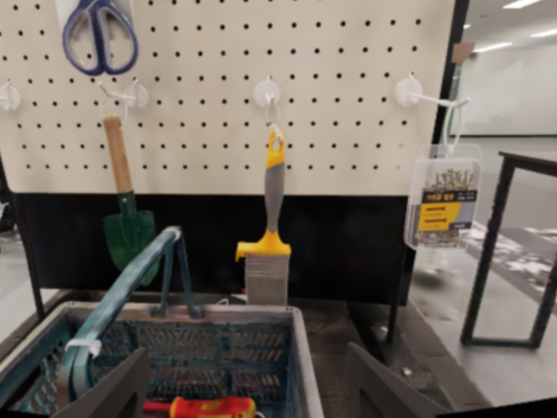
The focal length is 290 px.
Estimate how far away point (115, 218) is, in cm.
36.2
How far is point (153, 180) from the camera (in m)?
0.42
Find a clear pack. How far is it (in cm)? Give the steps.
Location: (431, 201)
Edges: (412, 172), (480, 182)
Size in the image = sqrt((480 - 412)^2 + (182 - 172)^2) = 69 px
Real size ≈ 6.8 cm
Distance = focal length * real size / size in the image = 290 * 6.8 / 69 = 28.6 cm
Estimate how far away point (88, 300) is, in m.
0.60
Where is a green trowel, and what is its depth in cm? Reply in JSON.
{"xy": [138, 235], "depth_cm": 36.2}
